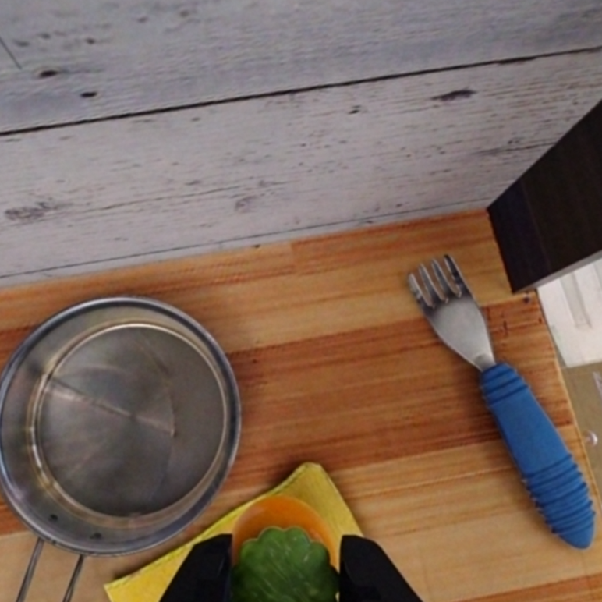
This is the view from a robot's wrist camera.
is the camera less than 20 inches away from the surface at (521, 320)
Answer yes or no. Yes
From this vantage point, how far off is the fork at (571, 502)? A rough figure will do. Somewhere near 9 inches.
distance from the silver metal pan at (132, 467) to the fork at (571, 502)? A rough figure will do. The distance is about 7 inches.
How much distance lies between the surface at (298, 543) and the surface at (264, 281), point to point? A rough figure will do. That's roughly 5 inches.
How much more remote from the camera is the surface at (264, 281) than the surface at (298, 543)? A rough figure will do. My estimate is 4 inches.
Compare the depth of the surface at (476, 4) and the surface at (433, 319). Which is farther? The surface at (433, 319) lies farther out.
